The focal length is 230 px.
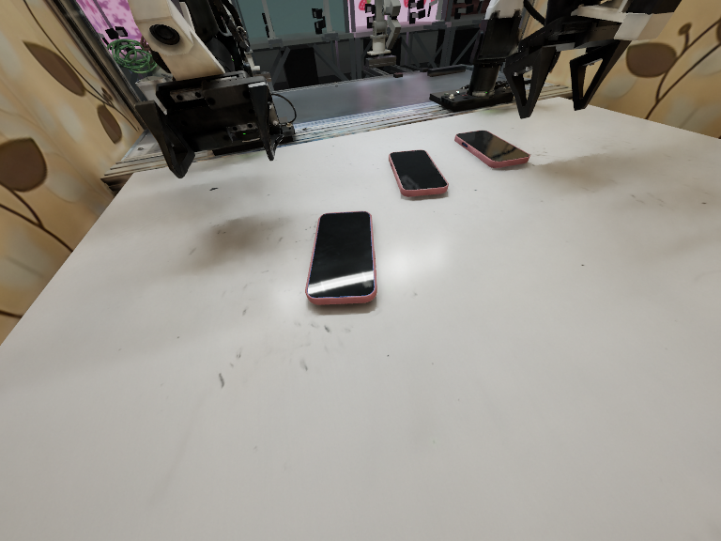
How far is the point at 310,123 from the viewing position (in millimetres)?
612

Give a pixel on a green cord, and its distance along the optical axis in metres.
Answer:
(126, 63), 0.705 metres

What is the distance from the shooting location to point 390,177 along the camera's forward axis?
404mm

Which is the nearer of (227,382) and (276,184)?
(227,382)

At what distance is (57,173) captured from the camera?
0.40 meters

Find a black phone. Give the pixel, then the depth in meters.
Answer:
(334, 257), 0.265 meters

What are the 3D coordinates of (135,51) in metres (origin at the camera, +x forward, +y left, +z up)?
(0.689, 0.680, 0.663)

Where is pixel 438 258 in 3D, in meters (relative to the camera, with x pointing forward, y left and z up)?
(0.270, -0.093, 0.014)

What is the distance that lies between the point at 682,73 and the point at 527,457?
2.816 feet

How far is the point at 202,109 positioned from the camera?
26.9 centimetres

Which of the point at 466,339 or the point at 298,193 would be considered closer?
the point at 466,339

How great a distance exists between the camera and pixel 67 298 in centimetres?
26.3

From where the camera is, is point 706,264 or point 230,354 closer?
point 230,354

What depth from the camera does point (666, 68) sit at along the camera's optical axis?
0.50 metres

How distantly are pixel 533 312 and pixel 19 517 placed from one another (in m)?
0.41

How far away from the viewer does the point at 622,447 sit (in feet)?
0.49

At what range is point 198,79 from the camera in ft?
0.84

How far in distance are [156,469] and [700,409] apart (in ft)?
1.26

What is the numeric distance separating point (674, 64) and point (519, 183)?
53.7 centimetres
